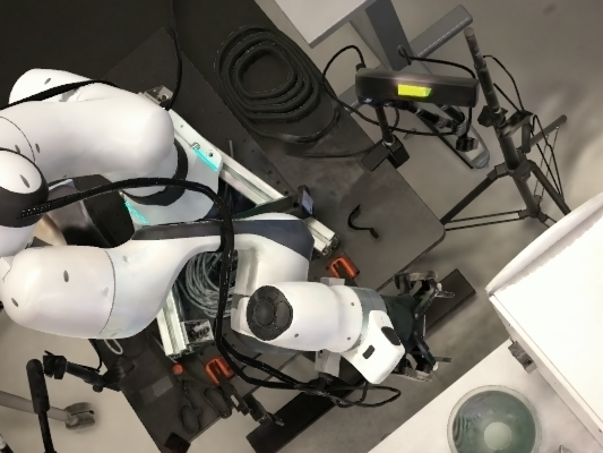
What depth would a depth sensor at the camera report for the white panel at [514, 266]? Approx. 1.62 metres.
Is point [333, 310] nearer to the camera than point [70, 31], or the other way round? Point [333, 310].
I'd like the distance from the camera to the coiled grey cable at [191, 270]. Approx. 1.91 metres.
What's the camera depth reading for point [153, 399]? Approx. 1.89 metres.
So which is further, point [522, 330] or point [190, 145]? Point [190, 145].
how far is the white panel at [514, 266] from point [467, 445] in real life Approx. 0.52 metres.
